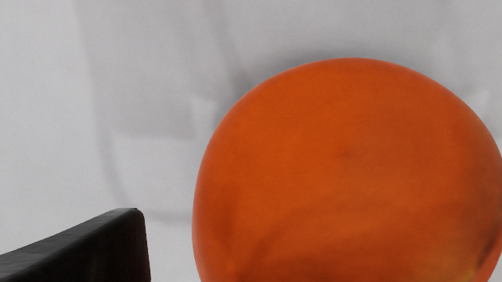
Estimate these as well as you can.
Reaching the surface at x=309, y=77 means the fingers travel 0.01 m to the left, 0.04 m up and 0.03 m forward.
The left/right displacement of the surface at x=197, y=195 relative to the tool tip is 0.04 m to the left.
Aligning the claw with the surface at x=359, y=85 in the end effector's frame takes 0.00 m to the right and 0.04 m up.
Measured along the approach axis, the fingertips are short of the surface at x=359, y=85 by 0.02 m.
